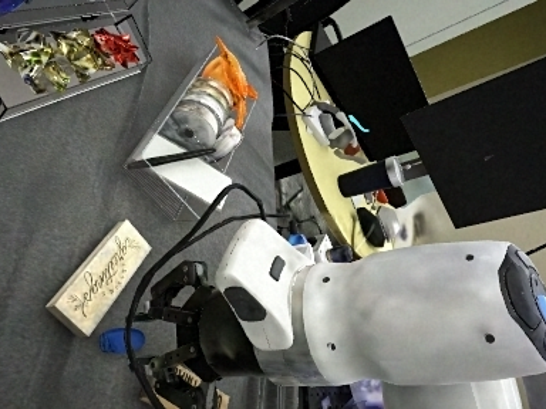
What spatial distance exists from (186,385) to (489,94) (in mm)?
1106

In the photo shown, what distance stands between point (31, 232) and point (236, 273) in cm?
26.6

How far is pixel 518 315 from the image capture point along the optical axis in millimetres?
214

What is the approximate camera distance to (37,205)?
40.6 cm

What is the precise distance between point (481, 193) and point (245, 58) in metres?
0.973

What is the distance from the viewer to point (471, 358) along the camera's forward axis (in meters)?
0.220

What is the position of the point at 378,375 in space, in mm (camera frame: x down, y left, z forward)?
(107, -65, 252)

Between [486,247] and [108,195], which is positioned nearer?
[486,247]

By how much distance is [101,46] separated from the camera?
0.511 meters

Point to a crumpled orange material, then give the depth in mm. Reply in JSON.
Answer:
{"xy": [218, 71], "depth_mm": 645}

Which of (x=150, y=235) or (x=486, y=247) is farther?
(x=150, y=235)

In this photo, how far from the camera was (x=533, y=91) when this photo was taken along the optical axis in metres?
1.099

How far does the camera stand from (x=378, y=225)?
1316mm

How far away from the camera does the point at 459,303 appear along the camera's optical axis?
221mm

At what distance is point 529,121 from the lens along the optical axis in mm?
1170

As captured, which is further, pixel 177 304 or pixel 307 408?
pixel 307 408

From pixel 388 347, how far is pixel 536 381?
0.572m

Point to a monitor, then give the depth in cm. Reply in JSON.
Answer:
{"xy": [478, 139], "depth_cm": 124.0}

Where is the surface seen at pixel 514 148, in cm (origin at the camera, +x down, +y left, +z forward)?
(-16.9, -71.8, 124.9)

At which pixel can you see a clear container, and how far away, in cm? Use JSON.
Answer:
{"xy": [184, 137], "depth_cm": 58.1}
